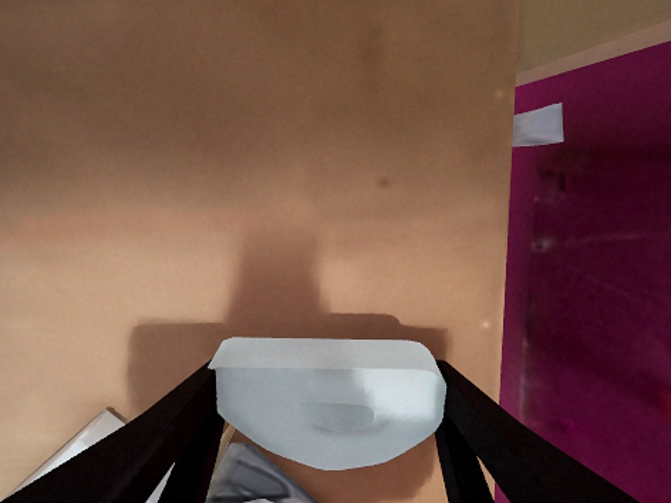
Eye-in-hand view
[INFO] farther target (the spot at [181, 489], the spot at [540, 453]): spot at [181, 489]
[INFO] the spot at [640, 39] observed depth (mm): 78
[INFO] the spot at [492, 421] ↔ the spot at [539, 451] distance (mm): 10
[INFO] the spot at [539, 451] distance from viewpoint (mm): 63
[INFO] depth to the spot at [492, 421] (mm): 72
